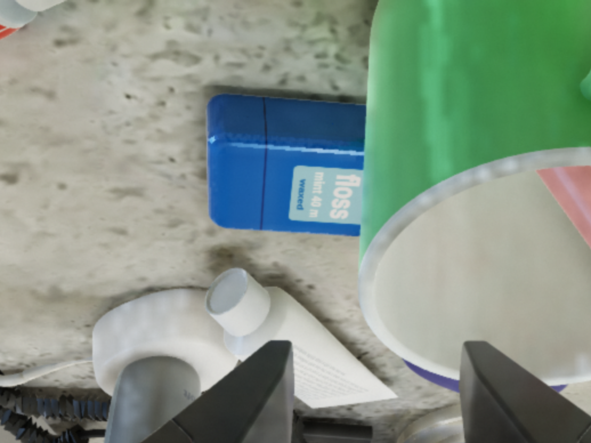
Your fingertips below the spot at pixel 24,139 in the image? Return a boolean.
true
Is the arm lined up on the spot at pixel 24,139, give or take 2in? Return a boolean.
false
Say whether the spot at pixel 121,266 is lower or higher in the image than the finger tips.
higher
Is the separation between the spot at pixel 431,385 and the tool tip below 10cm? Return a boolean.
false
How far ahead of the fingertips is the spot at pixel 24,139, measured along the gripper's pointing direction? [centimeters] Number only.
12.2
